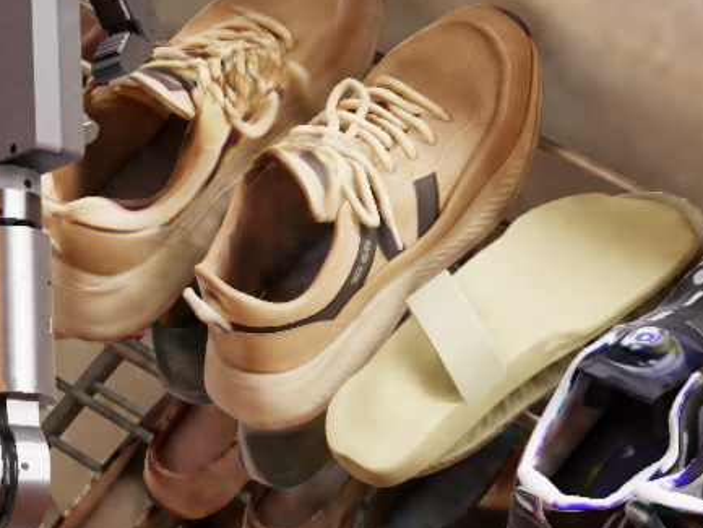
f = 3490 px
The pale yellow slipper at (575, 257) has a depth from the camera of 199 centimeters.
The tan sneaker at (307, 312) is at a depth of 199 centimeters.
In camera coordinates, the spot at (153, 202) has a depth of 205 centimeters.
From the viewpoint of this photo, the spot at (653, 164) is 216 centimeters away.
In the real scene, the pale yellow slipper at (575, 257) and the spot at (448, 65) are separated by 15 centimeters, point to point.
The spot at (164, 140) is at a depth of 215 centimeters.
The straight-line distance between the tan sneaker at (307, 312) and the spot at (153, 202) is 13 centimeters.
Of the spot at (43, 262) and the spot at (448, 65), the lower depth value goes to the spot at (43, 262).
